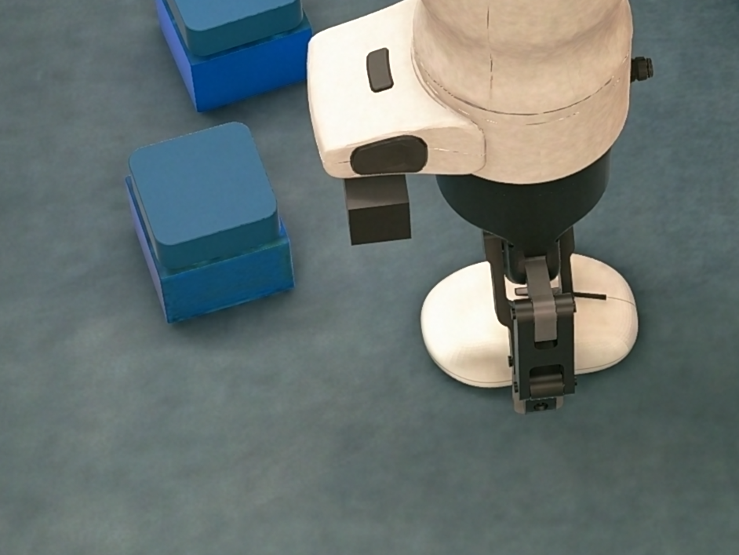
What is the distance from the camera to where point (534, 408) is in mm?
1306

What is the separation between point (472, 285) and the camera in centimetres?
133.7

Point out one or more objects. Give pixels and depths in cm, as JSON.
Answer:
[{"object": "blue cube", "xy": [181, 200], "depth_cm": 134.1}]

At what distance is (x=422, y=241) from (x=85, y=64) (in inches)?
7.94

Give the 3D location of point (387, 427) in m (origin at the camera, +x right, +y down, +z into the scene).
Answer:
(0.008, 0.068, 1.334)

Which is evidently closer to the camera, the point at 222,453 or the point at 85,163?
the point at 222,453

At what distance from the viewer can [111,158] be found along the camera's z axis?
143.0cm

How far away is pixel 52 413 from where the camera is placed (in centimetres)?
134.7

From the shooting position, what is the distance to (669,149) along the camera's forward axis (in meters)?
1.417

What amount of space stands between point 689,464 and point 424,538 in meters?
0.124

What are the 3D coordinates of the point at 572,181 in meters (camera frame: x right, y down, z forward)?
(0.083, -0.039, 1.209)

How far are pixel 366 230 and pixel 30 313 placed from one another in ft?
0.788

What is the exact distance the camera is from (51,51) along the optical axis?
1.470 m

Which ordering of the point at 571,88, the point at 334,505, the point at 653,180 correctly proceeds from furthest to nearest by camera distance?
the point at 653,180 > the point at 334,505 > the point at 571,88

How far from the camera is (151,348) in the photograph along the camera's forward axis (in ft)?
4.478

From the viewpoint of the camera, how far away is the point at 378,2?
147.9 centimetres

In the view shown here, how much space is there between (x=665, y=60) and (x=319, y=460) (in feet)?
0.924

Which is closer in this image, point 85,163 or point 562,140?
point 562,140
